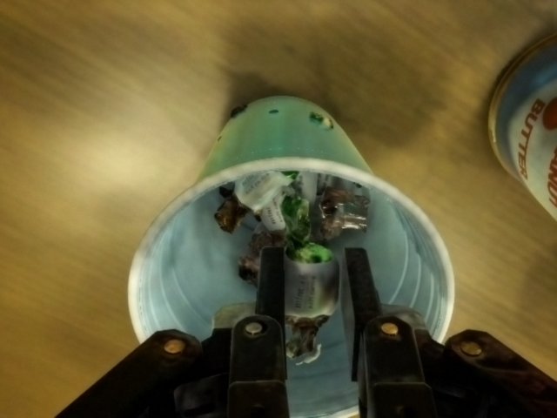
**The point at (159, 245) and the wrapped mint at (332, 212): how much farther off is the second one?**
66 millimetres

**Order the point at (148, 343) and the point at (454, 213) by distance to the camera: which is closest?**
The point at (148, 343)

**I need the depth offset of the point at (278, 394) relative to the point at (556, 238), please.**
-187 millimetres

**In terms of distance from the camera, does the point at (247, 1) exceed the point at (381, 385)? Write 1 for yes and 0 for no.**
1

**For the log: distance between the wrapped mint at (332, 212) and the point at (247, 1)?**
95 millimetres

